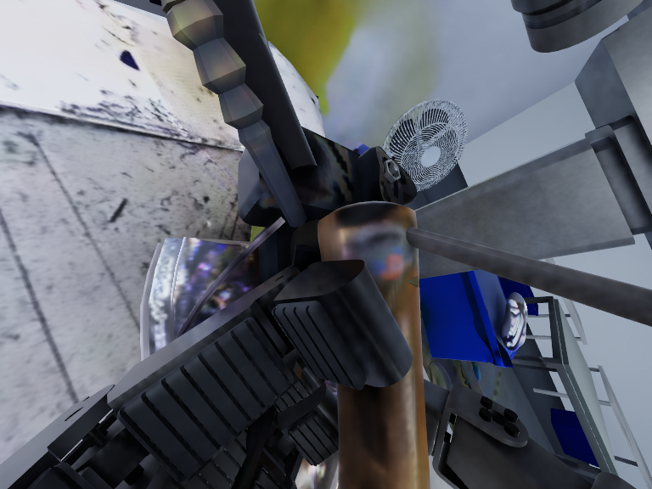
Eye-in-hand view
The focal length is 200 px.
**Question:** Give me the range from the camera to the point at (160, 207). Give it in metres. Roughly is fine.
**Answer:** 0.18

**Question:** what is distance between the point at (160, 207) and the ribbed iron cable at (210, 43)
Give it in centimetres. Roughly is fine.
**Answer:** 17

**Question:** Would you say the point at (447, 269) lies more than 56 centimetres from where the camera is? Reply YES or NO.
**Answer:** NO

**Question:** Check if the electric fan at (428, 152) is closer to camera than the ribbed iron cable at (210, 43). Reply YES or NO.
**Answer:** NO

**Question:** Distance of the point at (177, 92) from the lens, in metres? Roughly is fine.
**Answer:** 0.21

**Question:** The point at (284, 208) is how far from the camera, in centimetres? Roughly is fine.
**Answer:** 8

